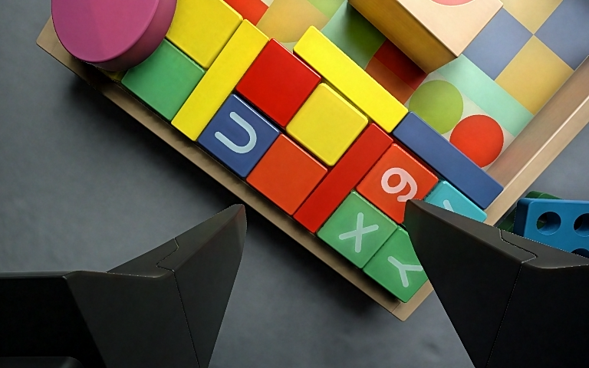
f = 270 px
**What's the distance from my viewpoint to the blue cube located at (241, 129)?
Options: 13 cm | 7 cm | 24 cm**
13 cm

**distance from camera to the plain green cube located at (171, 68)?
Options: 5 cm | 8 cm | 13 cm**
13 cm

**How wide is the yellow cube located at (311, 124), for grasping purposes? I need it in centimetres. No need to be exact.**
3 cm

